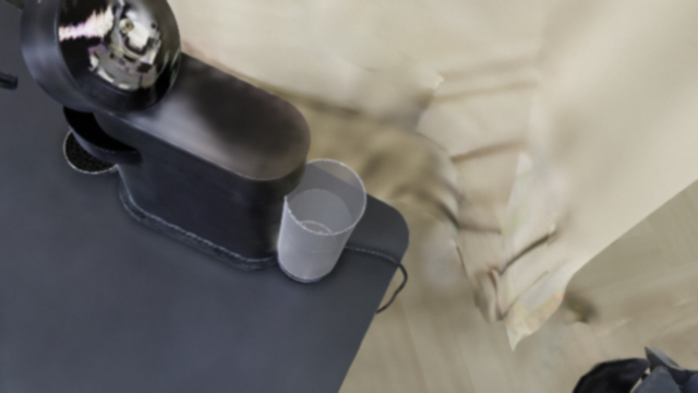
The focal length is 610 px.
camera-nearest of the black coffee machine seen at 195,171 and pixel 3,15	The black coffee machine seen at 195,171
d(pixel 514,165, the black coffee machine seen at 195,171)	0.503 meters
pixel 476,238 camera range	1.429 meters
